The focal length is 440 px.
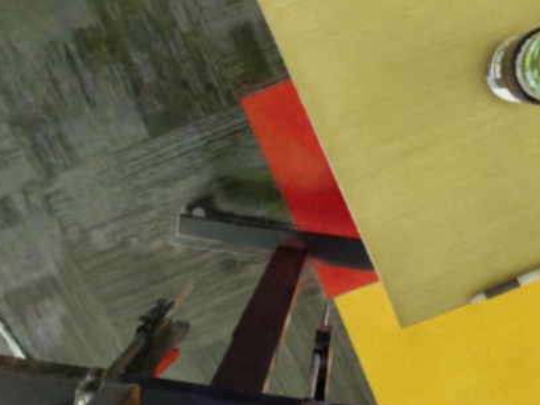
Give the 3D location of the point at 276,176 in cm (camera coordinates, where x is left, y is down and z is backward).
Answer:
(-3.0, -7.8, -123.1)

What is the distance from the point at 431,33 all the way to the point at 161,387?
0.437 metres

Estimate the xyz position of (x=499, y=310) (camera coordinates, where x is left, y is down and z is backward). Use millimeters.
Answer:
(-670, 315, -1190)

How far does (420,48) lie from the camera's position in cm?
39.6

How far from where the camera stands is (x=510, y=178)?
40.7cm

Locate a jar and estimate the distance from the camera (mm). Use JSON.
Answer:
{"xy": [491, 63], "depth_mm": 363}

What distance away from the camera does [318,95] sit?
1.409 ft

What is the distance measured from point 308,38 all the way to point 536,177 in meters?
0.270

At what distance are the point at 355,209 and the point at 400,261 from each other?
7.5cm

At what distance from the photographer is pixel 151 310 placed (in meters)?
0.555

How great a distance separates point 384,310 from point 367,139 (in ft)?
3.112

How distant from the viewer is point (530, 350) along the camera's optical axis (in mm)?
1200

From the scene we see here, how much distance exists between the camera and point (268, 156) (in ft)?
4.009

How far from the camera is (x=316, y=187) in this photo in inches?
47.86

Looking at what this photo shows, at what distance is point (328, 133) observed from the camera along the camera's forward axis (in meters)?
0.437
